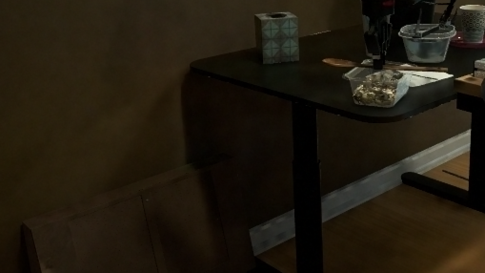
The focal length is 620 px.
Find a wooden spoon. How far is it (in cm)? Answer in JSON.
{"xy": [423, 69], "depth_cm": 139.0}
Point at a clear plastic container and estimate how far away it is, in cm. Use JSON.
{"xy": [399, 85], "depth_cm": 139.5}
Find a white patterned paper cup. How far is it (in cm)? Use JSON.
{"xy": [468, 19], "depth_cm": 193.2}
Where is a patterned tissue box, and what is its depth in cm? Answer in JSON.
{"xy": [274, 44], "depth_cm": 181.4}
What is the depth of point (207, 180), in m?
1.95
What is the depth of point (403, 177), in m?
2.69
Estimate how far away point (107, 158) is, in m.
1.78
